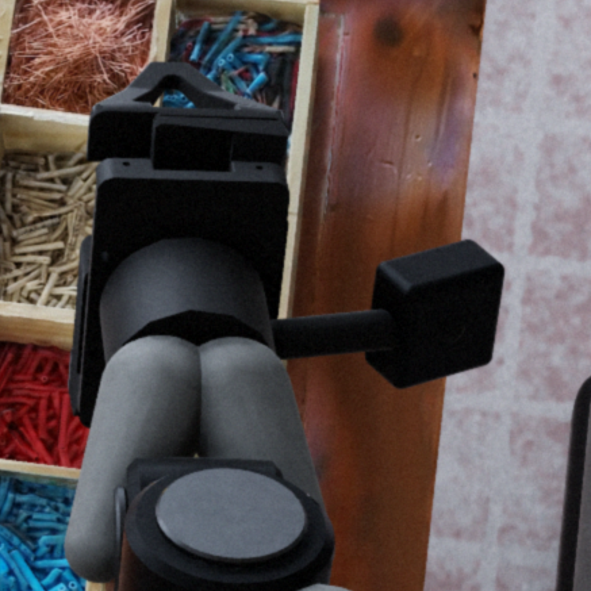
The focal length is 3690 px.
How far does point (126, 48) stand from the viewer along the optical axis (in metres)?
1.554

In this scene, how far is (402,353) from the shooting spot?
49.44 inches

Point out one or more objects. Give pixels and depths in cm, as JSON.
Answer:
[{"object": "pile beige sleeves", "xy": [76, 181], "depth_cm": 156.0}]

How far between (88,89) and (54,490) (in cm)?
17.5

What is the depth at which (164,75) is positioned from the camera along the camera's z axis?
130.6 centimetres

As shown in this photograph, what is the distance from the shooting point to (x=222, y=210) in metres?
1.238

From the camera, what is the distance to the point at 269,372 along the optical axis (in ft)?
3.945

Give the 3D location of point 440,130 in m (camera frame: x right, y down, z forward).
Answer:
(0.063, -0.072, 1.601)

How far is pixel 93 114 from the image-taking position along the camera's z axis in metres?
1.247

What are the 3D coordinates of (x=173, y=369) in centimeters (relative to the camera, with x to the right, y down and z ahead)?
(-3.9, 2.4, 119.5)

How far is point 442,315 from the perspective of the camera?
125.5cm

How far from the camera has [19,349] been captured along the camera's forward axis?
1.530 meters

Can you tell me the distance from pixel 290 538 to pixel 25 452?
0.417m
